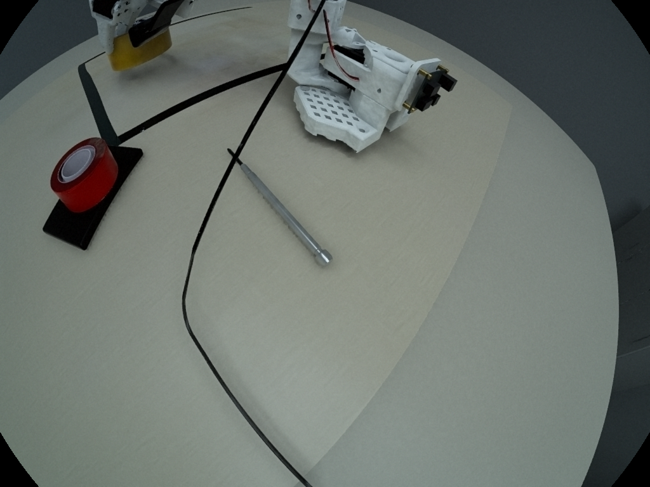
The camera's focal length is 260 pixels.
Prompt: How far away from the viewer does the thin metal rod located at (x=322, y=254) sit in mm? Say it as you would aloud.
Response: one hundred fifty-two millimetres

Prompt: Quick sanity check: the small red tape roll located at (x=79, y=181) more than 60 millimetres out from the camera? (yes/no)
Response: yes

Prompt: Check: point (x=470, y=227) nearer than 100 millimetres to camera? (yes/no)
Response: no

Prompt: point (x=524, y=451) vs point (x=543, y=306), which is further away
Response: point (x=543, y=306)

